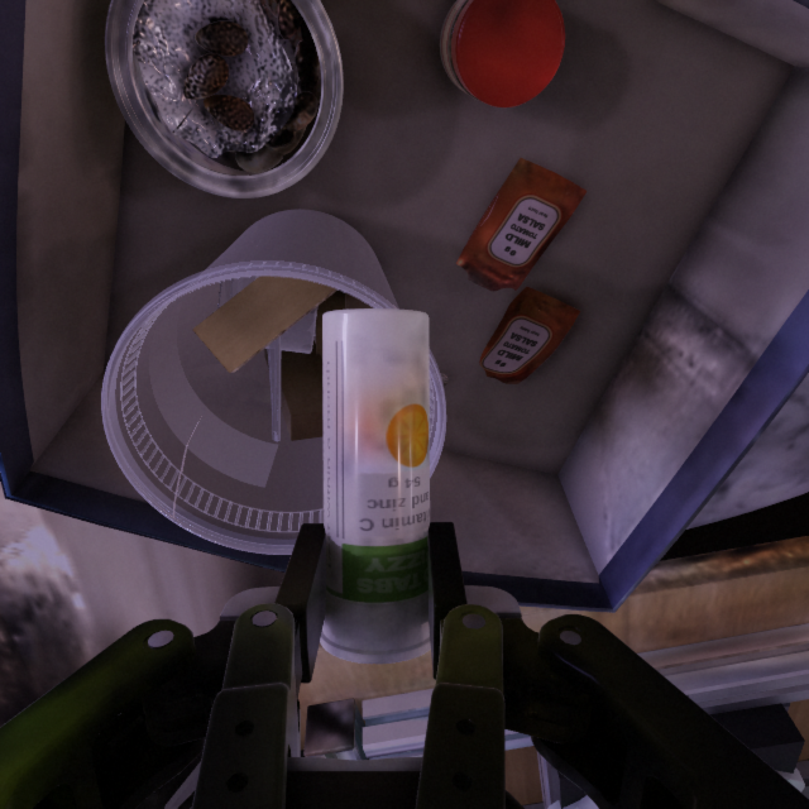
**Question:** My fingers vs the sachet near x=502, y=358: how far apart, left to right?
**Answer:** right by 0.07 meters

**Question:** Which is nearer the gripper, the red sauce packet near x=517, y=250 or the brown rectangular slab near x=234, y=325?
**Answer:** the brown rectangular slab

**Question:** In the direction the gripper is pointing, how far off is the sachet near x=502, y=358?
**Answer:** 0.21 meters

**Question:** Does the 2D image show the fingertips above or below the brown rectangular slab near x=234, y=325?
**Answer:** below

